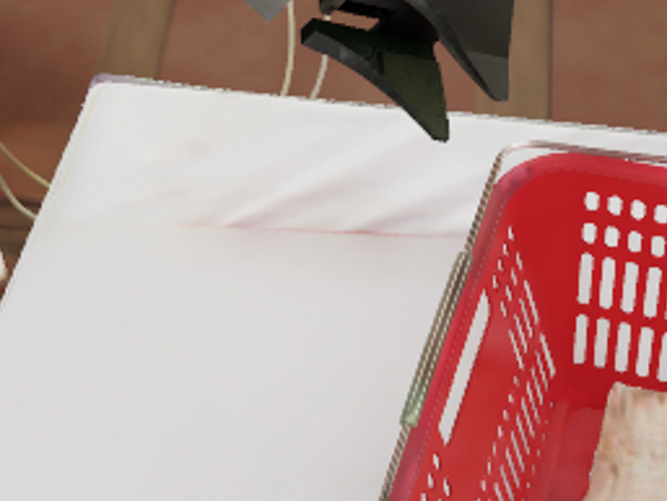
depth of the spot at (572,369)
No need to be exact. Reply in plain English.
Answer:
It's 121 centimeters away.
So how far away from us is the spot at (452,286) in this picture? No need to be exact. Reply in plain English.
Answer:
Depth: 101 centimeters.
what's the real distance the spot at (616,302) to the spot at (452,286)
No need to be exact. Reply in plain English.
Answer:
approx 19 centimeters
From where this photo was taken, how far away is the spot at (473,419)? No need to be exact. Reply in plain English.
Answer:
It's 104 centimeters away.
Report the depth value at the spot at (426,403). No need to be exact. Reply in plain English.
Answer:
Around 97 centimeters.
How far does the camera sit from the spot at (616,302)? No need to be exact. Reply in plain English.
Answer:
115 centimeters.
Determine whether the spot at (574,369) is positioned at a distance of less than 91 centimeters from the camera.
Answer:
no
